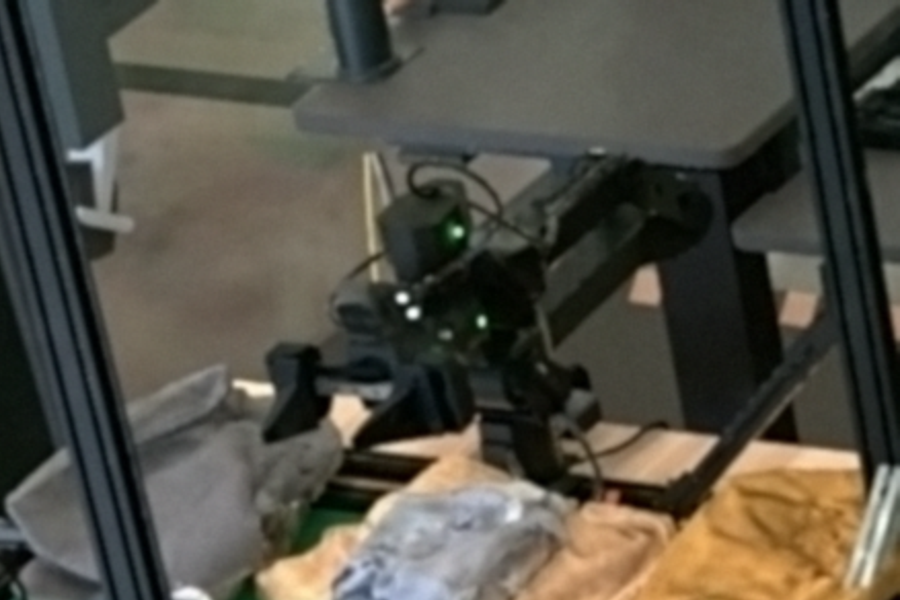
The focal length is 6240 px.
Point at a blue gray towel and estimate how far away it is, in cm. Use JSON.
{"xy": [438, 586], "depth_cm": 471.5}
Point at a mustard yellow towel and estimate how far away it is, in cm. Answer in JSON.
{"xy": [767, 586], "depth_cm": 468.7}
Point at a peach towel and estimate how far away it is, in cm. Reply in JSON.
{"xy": [617, 551], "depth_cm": 476.4}
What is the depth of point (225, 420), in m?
5.080
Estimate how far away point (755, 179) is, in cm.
519.6
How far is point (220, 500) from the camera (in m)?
4.960
